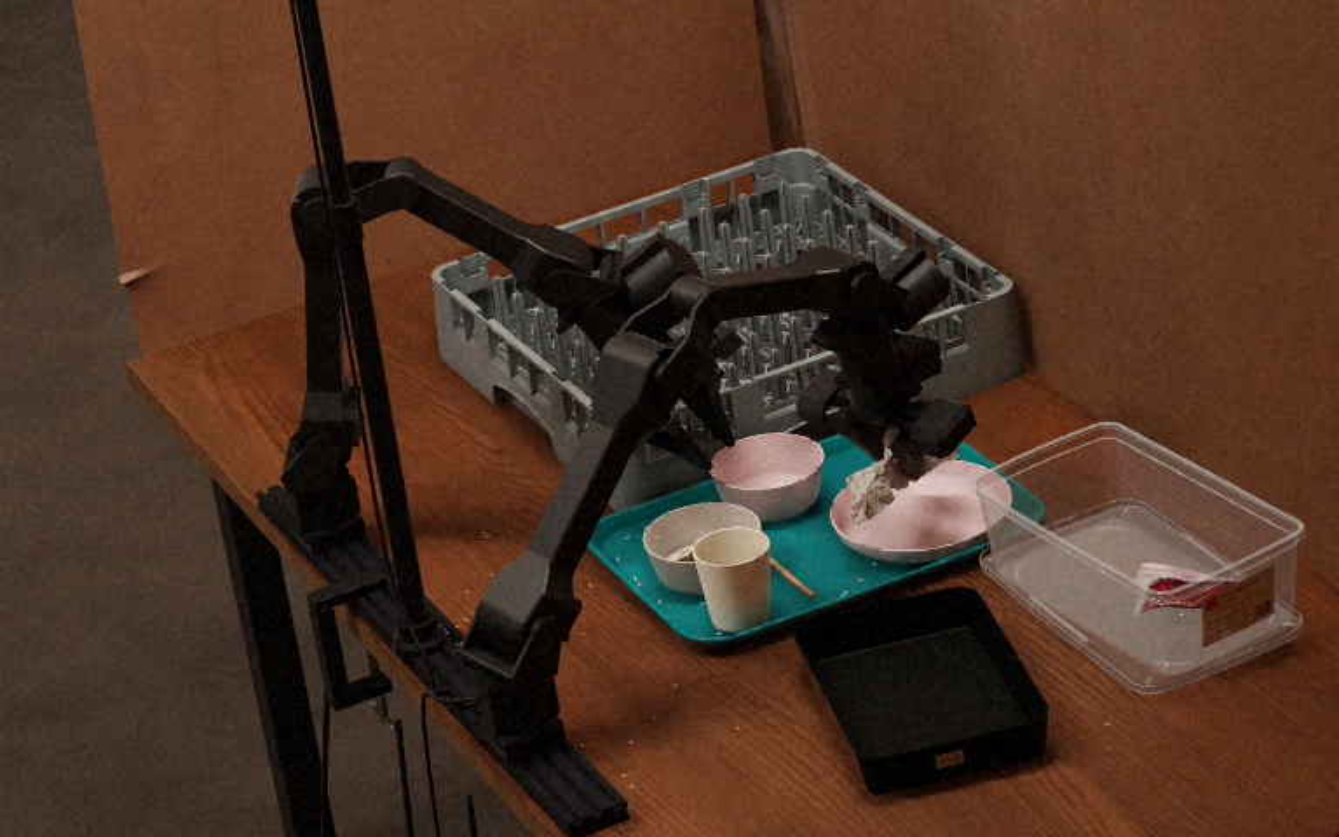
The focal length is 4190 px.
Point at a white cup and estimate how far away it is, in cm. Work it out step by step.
Location: (727, 588)
Edge pixels: (703, 588), (770, 569)
Size in pixels = √((770 − 703)² + (588 − 569)²) = 70 px
Actual size ≈ 6.9 cm
Depth = focal length × actual size ÷ size in pixels = 4190 × 6.9 ÷ 70 = 413.0 cm
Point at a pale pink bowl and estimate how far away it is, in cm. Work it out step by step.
Location: (740, 476)
Edge pixels: (711, 476), (821, 476)
Size in pixels = 821 − 711 = 110 px
Actual size ≈ 11.8 cm
Depth = focal length × actual size ÷ size in pixels = 4190 × 11.8 ÷ 110 = 449.5 cm
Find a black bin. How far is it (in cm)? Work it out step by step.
Location: (935, 708)
Edge pixels: (826, 711), (1023, 665)
Size in pixels = √((1023 − 826)² + (711 − 665)²) = 202 px
Actual size ≈ 19.4 cm
Depth = focal length × actual size ÷ size in pixels = 4190 × 19.4 ÷ 202 = 402.4 cm
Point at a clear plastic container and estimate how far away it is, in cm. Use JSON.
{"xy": [1146, 680], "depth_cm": 393.0}
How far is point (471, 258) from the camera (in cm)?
472.0
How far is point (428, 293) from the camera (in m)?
4.885
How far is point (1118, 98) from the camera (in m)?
4.138
